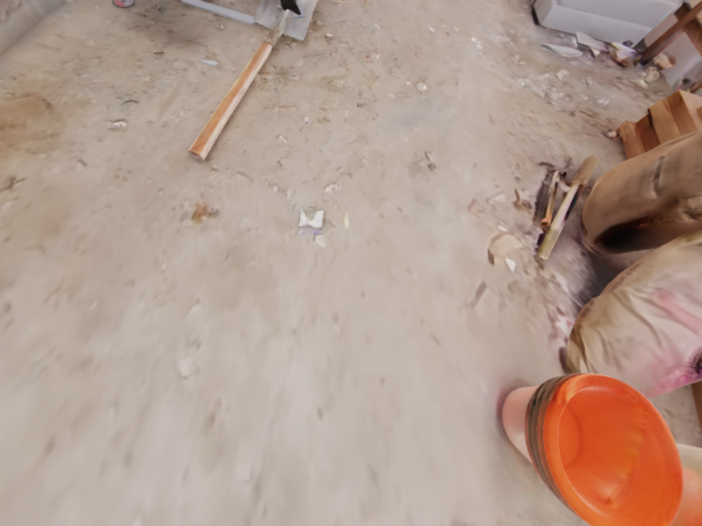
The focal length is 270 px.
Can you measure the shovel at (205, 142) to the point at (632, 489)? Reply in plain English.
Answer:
The Euclidean distance from the shovel at (205, 142) to the point at (632, 489) measures 137.3 cm.
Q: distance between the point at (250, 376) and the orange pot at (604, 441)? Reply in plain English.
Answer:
From the point at (250, 376) to the orange pot at (604, 441) it is 85.2 cm.
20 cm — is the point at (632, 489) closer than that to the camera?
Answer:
No
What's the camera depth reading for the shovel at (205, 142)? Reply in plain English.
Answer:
In camera coordinates, the shovel at (205, 142) has a depth of 85.4 cm.
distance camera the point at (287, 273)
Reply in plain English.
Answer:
Relative to the camera, the point at (287, 273) sits at a depth of 78.0 cm.
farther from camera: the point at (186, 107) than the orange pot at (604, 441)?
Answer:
Yes
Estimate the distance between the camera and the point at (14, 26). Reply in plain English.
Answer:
The point at (14, 26) is at a depth of 90.5 cm.
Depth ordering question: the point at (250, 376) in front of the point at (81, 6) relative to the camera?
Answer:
Yes
